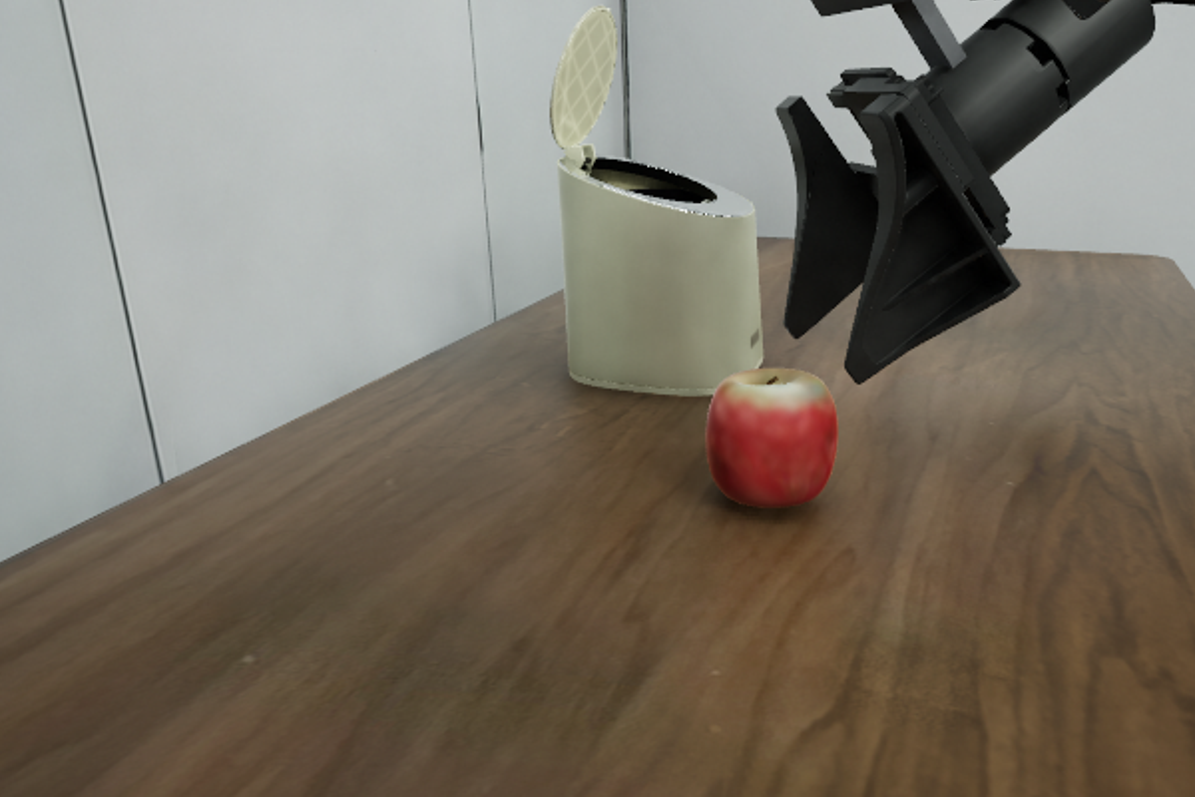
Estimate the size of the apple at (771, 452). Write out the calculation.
True size ≈ 7.2 cm
Opposite edges: (771, 369), (771, 508)
Size in the image = 508 - 369 = 139 px
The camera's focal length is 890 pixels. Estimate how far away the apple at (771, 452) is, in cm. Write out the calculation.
Distance = focal length · true size / size in the image = 890 · 7.2 / 139 = 46.1 cm
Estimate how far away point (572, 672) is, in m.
0.33
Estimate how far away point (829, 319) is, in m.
0.79
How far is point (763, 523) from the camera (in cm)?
43.7
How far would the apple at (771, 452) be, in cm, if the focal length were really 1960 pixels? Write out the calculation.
Distance = focal length · true size / size in the image = 1960 · 7.2 / 139 = 101.5 cm
